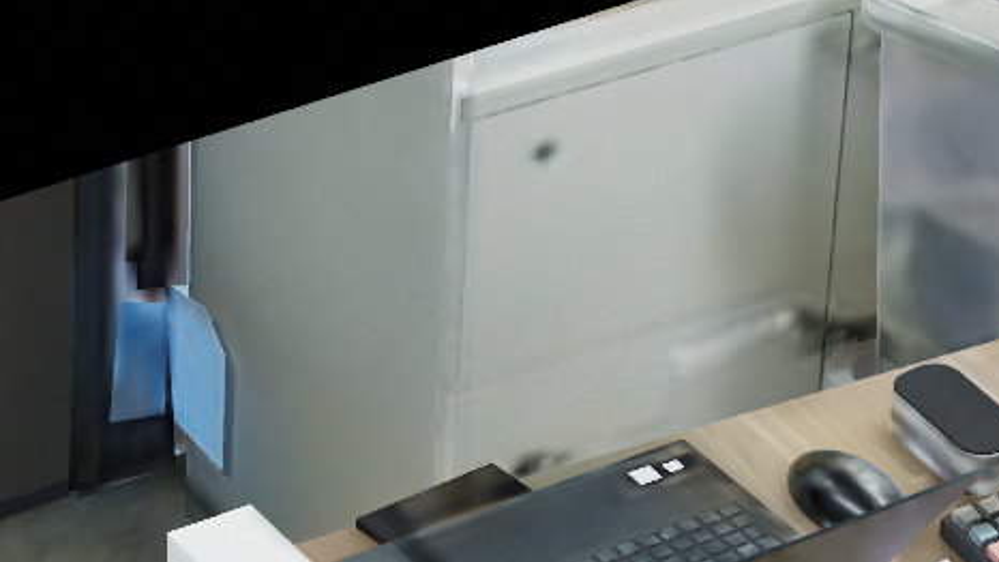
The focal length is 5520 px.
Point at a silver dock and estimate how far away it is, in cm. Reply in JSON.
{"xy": [935, 430], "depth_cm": 399.5}
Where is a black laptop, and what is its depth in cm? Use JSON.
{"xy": [607, 543], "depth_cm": 388.6}
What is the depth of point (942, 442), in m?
3.992
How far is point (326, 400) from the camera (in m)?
5.021
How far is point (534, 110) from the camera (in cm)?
474.3
